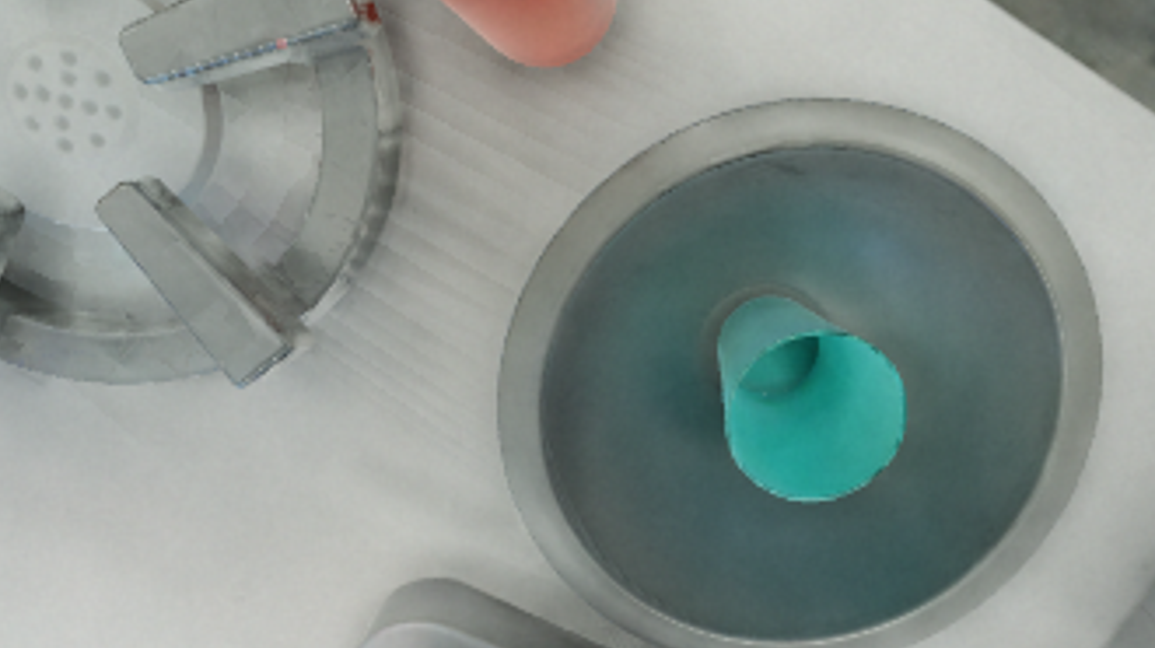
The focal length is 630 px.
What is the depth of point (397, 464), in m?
0.173
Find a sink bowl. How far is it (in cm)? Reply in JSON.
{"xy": [1020, 352], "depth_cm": 18.7}
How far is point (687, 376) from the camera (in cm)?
23.3
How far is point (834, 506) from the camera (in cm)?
22.4
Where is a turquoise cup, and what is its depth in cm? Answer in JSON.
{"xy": [813, 432], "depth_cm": 20.3}
